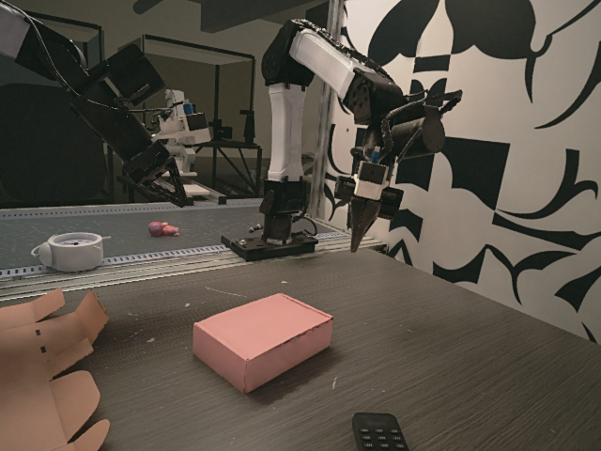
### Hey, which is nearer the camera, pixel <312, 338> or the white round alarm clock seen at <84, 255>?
Pixel <312, 338>

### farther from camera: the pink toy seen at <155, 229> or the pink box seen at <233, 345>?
The pink toy

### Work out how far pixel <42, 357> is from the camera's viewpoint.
Around 0.450 m

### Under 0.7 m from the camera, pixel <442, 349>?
Yes

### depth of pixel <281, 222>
Around 0.843 m

